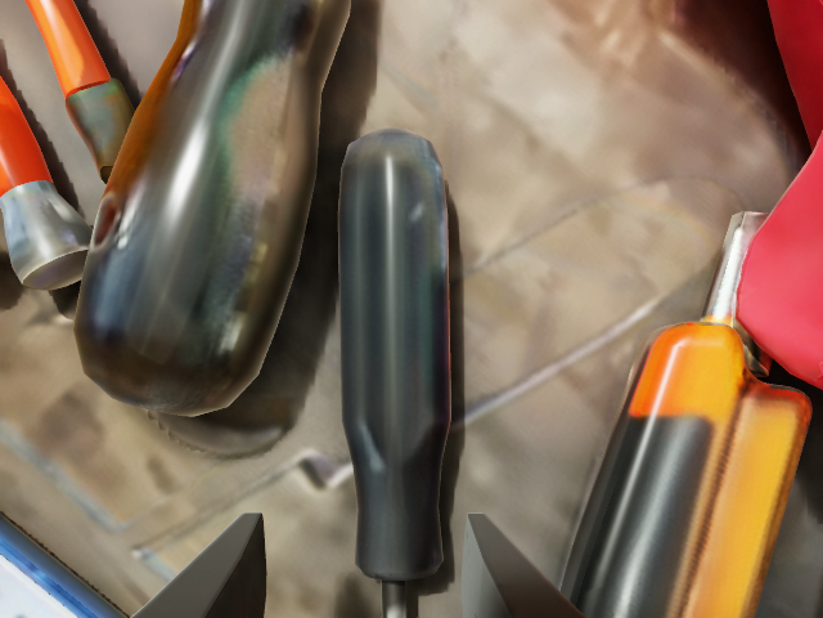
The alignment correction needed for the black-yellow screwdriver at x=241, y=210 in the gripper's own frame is 0.8 inches to the left and 1.7 inches up.
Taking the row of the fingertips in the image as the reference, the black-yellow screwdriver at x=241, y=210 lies above it.
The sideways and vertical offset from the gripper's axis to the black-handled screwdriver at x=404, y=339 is 0.3 inches to the right and 0.7 inches up.
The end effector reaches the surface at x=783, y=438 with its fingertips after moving 2.9 inches to the right, 0.1 inches up and 0.9 inches forward.
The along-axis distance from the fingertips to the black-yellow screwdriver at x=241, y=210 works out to 1.2 inches.
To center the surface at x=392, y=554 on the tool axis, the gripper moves 0.2 inches to the right and 0.6 inches down.
